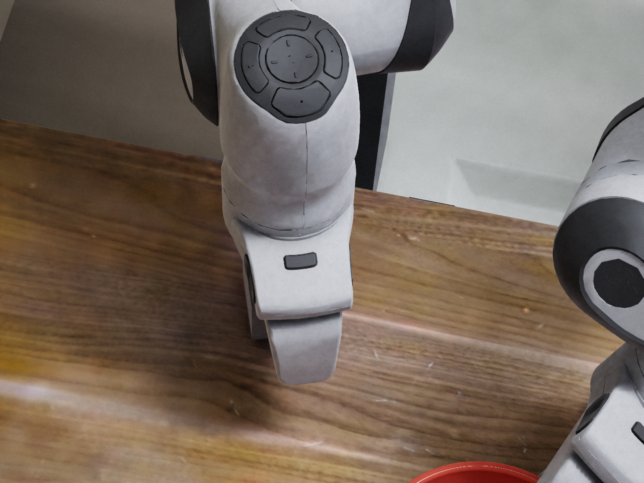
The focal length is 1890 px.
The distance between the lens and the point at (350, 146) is 3.8ft.
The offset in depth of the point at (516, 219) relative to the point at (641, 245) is 1.1ft.
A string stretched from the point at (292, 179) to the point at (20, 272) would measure 1.1ft.
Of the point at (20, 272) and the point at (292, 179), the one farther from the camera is the point at (20, 272).
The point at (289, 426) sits 4.4ft from the camera.
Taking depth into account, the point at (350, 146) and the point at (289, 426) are 0.9ft apart.
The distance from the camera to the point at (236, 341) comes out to 4.6ft.
